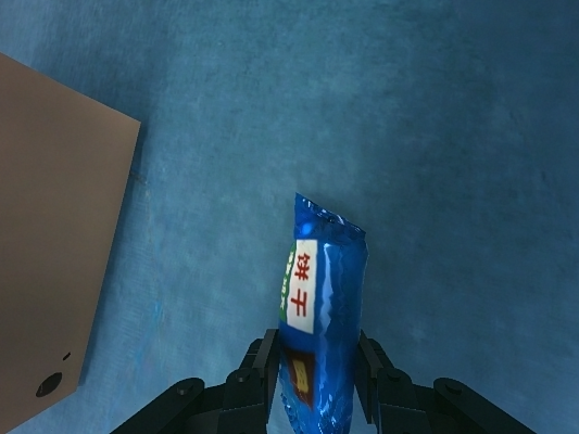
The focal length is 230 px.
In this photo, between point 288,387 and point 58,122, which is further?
point 58,122

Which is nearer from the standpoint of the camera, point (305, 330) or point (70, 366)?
point (305, 330)

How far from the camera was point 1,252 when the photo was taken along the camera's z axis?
14.0cm

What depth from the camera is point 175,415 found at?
0.071m

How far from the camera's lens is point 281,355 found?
0.423 feet

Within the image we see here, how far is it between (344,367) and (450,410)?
0.042m

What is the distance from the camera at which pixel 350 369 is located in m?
0.103

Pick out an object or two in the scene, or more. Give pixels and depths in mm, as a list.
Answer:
- blue cookie packet [329, 269]: 102 mm

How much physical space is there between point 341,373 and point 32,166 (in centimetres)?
19.7

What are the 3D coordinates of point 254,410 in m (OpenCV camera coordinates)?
(-0.008, 0.053, 0.064)

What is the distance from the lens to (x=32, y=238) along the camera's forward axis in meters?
0.151

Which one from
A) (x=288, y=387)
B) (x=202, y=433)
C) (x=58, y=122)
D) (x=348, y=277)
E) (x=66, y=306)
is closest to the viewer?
(x=202, y=433)

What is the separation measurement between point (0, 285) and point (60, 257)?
0.028 m

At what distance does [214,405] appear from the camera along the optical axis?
80mm

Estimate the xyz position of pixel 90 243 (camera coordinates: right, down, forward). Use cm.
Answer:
(-14.2, 2.0, 18.3)

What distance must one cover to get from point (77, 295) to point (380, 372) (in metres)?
0.213

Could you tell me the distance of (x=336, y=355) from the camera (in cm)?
10.0

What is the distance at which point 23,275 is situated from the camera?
151mm
